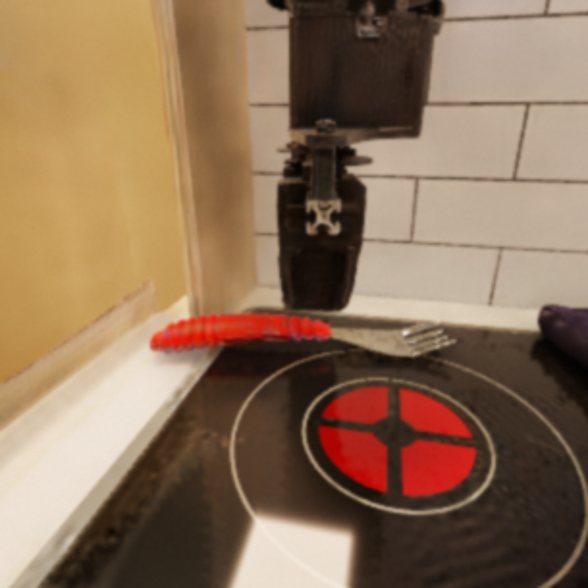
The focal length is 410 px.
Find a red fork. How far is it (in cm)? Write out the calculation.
Position in the image: (234, 330)
Opposite edges: (156, 332), (450, 337)
Size in the image = sqrt((450 - 156)**2 + (337 - 332)**2) = 294 px
Physical size ~ 13.1 cm
Distance = focal length * physical size / size in the image = 410 * 13.1 / 294 = 18.3 cm
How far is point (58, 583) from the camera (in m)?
0.091
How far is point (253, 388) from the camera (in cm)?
15.8
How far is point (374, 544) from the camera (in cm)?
9.9
